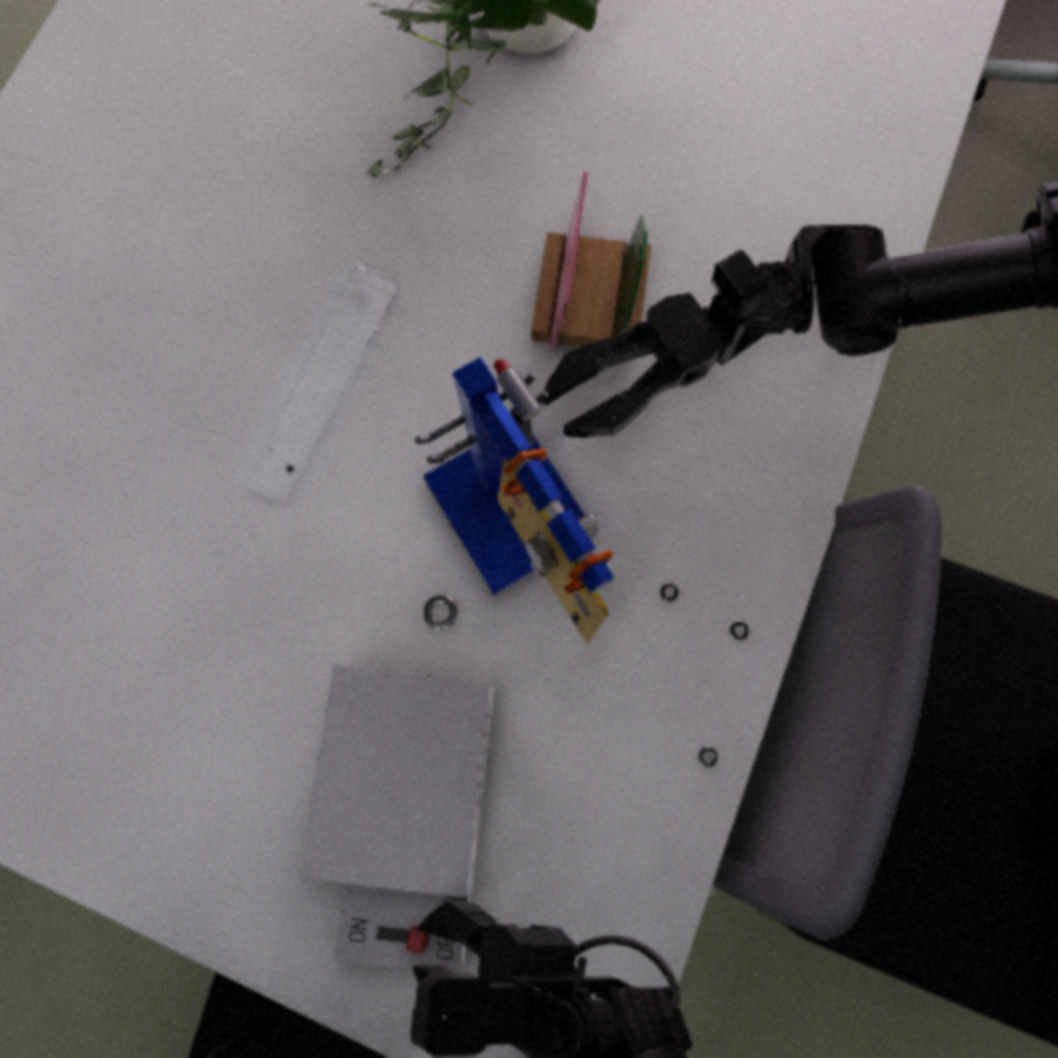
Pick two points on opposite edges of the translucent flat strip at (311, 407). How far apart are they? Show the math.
Real size ≈ 29.6 cm
Edges: (266, 497), (378, 277)
Apparent size = √((378 - 266)² + (497 - 277)²) = 247 px
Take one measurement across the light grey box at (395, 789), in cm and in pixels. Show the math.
Real size ≈ 27.0 cm
Edges: (376, 966), (409, 672)
Apparent size = √((409 - 376)² + (966 - 672)²) = 296 px
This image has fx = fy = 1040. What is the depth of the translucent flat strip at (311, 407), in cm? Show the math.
Depth = focal length × real size / apparent size = 1040 × 29.6 / 247 = 124.6 cm
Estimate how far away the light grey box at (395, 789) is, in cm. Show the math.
Depth = focal length × real size / apparent size = 1040 × 27.0 / 296 = 94.9 cm
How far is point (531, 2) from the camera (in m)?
1.17
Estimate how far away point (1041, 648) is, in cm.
150.1
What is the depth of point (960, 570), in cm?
154.2
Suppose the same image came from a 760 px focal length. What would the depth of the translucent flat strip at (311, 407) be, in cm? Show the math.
Depth = focal length × real size / apparent size = 760 × 29.6 / 247 = 91.1 cm
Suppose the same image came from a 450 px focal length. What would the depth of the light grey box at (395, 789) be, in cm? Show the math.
Depth = focal length × real size / apparent size = 450 × 27.0 / 296 = 41.0 cm
